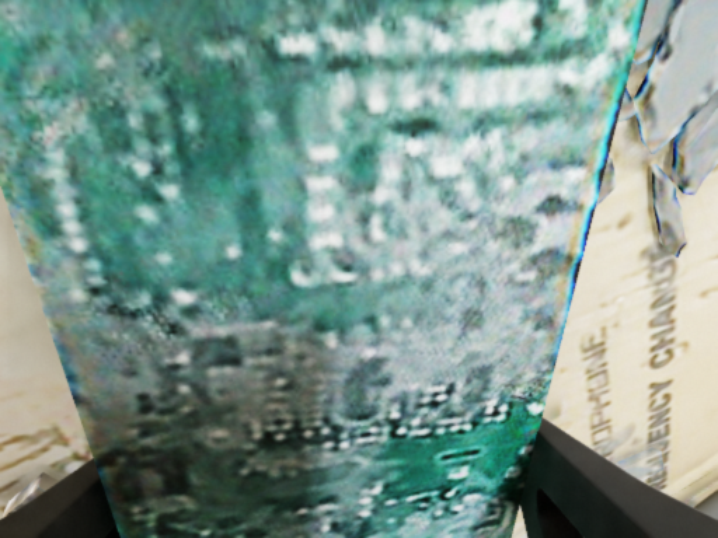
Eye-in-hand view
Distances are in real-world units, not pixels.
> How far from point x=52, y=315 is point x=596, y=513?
Roughly 3.0 in.
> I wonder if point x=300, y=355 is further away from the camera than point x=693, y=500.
No.
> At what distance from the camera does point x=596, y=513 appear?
The depth is 3.1 in.
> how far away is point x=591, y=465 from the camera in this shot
Somewhere near 3.4 in.
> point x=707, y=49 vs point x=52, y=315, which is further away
Point x=707, y=49 sits farther back.
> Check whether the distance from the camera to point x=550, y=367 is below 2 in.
No.
